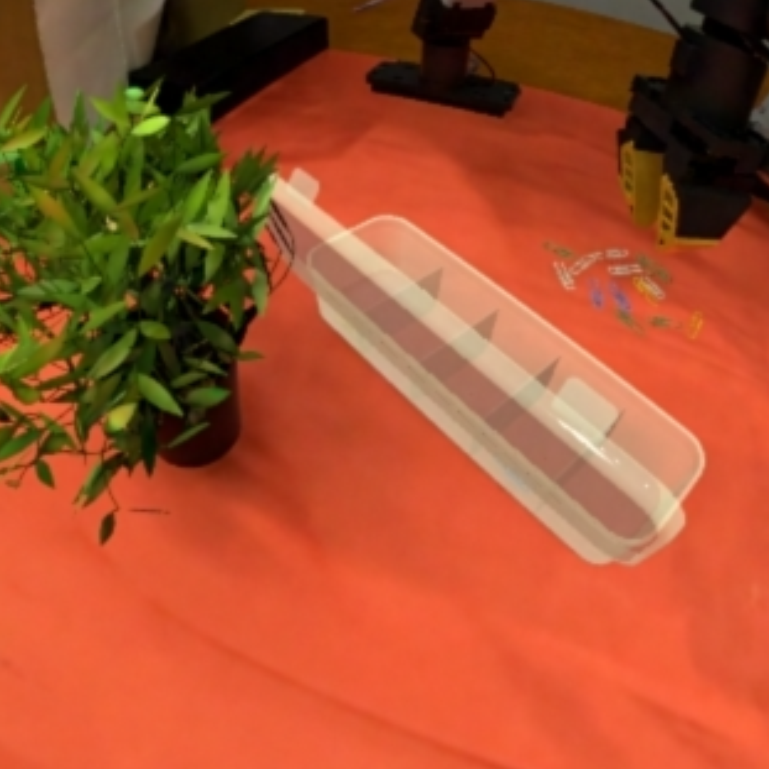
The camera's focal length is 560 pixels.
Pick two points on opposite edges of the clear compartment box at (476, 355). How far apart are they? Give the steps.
Physical size ≈ 9.5 cm
Endpoints: (427, 417), (520, 301)
Size in pixels = sqrt((520 - 427)^2 + (417 - 301)^2) = 149 px
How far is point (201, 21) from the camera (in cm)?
80.4
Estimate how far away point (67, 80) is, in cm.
49.4
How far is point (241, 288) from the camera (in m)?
0.217
